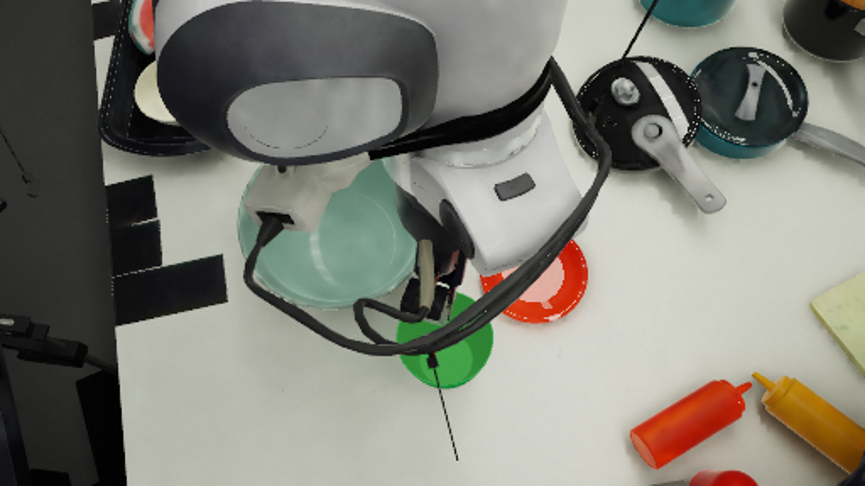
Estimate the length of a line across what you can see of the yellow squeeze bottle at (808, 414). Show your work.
True size ≈ 3.4 cm
Endpoints: (795, 432), (821, 398)
Size in pixels = √((821 - 795)² + (432 - 398)²) = 43 px
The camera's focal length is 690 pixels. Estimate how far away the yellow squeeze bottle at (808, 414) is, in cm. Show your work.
Depth = focal length · true size / size in pixels = 690 · 3.4 / 43 = 54.6 cm
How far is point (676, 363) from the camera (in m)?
0.60
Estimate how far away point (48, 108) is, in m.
1.66
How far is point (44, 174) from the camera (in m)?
1.59
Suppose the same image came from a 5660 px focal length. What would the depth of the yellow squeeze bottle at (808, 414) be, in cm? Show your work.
Depth = focal length · true size / size in pixels = 5660 · 3.4 / 43 = 447.5 cm
